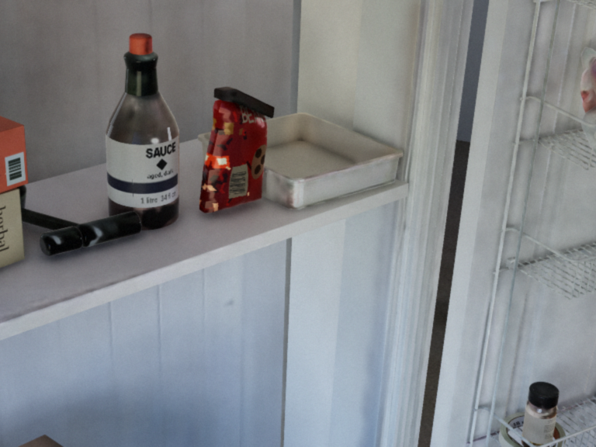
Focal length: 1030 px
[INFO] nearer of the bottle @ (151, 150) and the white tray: The bottle.
